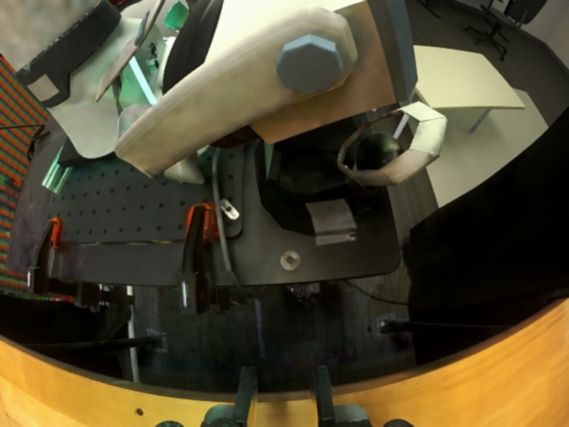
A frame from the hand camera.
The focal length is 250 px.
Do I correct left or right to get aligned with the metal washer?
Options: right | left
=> right
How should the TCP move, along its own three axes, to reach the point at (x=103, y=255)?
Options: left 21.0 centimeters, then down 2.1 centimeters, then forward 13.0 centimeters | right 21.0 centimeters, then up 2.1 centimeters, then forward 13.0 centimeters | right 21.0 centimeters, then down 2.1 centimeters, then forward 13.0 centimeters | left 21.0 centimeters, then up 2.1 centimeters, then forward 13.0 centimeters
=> left 21.0 centimeters, then up 2.1 centimeters, then forward 13.0 centimeters
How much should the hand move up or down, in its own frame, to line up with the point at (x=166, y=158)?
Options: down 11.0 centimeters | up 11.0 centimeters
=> up 11.0 centimeters
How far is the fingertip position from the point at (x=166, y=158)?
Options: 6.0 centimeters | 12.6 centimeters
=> 12.6 centimeters
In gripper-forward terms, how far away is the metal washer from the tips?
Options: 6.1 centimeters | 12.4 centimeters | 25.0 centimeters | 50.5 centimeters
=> 12.4 centimeters
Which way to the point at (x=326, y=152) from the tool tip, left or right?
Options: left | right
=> right
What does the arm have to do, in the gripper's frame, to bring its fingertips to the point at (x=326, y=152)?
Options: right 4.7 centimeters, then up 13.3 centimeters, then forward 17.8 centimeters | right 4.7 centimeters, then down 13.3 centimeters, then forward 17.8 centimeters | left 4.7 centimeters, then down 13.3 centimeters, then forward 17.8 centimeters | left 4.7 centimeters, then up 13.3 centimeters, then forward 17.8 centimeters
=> right 4.7 centimeters, then up 13.3 centimeters, then forward 17.8 centimeters
